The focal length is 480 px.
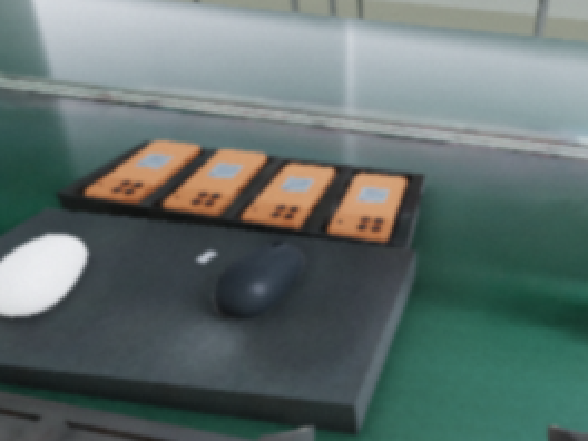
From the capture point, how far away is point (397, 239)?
57.9cm

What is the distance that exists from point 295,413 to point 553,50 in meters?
1.37

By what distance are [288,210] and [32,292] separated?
269 mm

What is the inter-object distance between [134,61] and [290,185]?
2.575 ft

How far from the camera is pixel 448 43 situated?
141.2 cm

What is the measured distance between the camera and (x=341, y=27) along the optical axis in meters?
1.60

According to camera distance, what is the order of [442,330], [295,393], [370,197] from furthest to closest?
[370,197], [442,330], [295,393]

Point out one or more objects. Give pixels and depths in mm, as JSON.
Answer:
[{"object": "white mouse", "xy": [36, 261], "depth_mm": 553}, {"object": "tray", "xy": [7, 419], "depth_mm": 464}, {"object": "black mouse", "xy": [257, 277], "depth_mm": 480}, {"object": "foam board", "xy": [248, 370], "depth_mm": 427}]

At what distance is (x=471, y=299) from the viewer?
1.656ft

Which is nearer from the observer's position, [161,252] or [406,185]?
[161,252]

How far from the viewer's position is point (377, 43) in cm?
143.2

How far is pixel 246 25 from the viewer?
5.377ft

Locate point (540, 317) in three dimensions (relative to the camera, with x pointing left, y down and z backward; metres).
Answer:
(-0.264, 0.104, -0.464)

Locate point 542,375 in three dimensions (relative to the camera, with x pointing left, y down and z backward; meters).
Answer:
(-0.234, 0.147, -0.402)

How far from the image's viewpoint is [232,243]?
23.63 inches

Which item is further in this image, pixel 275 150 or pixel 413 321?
pixel 275 150

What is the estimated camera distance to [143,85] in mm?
1196

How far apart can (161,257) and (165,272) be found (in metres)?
0.03
